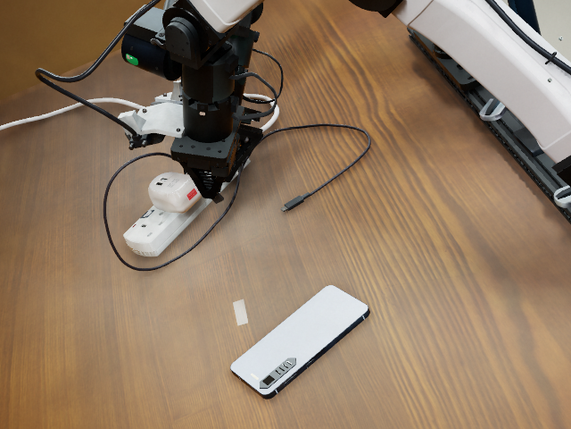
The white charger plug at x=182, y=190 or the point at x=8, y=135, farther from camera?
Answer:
The point at x=8, y=135.
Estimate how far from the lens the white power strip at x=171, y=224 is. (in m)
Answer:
1.23 m.
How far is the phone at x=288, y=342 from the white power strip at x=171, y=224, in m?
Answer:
0.29 m.
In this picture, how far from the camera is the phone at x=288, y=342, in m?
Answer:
1.01 m.
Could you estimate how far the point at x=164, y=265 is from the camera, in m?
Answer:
1.20 m.
